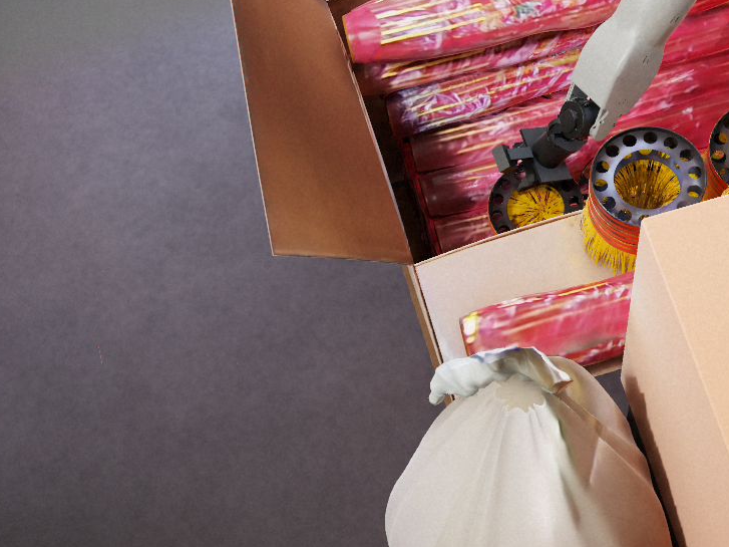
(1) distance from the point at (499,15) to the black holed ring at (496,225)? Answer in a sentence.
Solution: The Euclidean distance from the point at (499,15) to the black holed ring at (496,225) measures 1.2 ft.
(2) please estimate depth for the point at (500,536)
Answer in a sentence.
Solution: From where the picture was taken, the point at (500,536) is about 5.6 ft away.
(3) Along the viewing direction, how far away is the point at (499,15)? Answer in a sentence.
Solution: The estimated depth of the point at (499,15) from the camera is 7.2 ft.
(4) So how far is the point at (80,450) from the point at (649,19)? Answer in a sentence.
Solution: From the point at (80,450) to the point at (649,19) it is 5.0 ft.
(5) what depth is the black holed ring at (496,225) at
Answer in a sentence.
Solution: The black holed ring at (496,225) has a depth from the camera of 7.6 ft.
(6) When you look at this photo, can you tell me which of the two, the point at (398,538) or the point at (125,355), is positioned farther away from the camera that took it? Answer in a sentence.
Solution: Given the point at (398,538) and the point at (125,355), the farther one from the lens is the point at (125,355).
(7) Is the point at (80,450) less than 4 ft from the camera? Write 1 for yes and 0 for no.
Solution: 0
